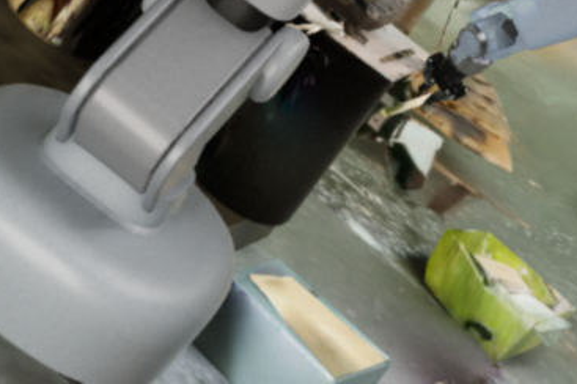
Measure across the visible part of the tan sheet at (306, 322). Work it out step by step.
Real size ≈ 26.6 cm
Endpoints: (251, 273), (361, 370)
Size in the image = sqrt((361 - 251)^2 + (370 - 273)^2) = 147 px
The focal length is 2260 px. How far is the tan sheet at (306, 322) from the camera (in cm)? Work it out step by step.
Depth = focal length * real size / size in the image = 2260 * 26.6 / 147 = 409.0 cm
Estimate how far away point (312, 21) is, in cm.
423.9
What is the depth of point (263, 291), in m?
4.13
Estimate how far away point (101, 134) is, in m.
3.67
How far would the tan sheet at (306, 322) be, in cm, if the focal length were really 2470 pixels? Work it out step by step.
Depth = focal length * real size / size in the image = 2470 * 26.6 / 147 = 447.0 cm
